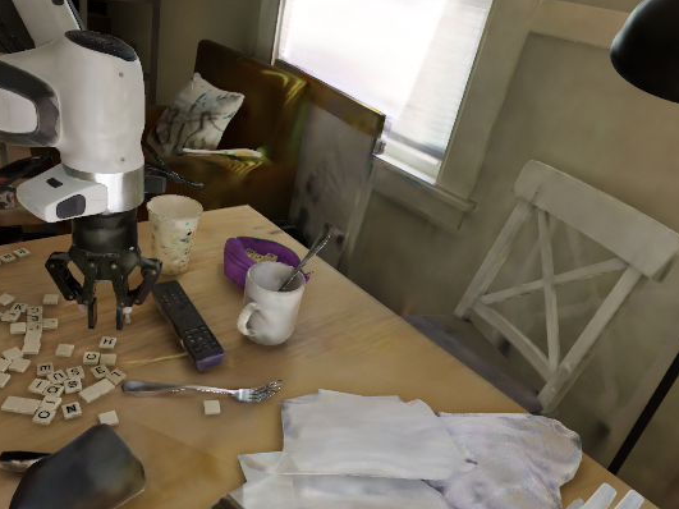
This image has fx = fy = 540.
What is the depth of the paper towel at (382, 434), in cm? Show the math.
Physical size ≈ 19.8 cm
Edges: (282, 430), (451, 437)
Apparent size = √((451 - 282)² + (437 - 430)²) = 169 px
Depth = focal length × physical size / apparent size = 540 × 19.8 / 169 = 63.3 cm
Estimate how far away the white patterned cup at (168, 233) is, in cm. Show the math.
Physical size ≈ 7.0 cm
Edges: (149, 228), (192, 240)
Apparent size = √((192 - 149)² + (240 - 228)²) = 45 px
Depth = focal length × physical size / apparent size = 540 × 7.0 / 45 = 84.0 cm
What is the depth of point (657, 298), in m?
1.34
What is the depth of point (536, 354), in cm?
130.0
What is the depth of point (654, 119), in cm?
128.3
